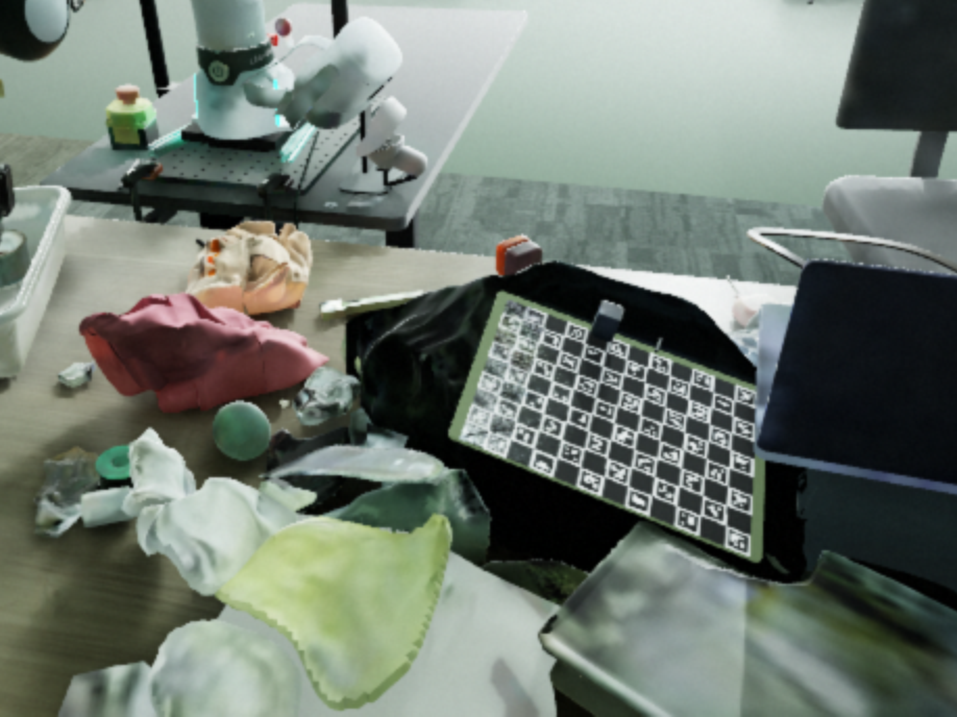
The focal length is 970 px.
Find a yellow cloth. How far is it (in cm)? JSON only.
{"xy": [311, 580], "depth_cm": 75.7}
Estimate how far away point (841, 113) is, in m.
2.041
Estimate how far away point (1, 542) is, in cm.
90.3
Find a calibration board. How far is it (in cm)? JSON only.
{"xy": [701, 432], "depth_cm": 84.8}
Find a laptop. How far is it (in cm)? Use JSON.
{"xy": [937, 392], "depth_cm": 70.8}
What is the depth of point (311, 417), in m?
0.944
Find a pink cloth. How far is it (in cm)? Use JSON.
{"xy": [151, 334], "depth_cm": 102.2}
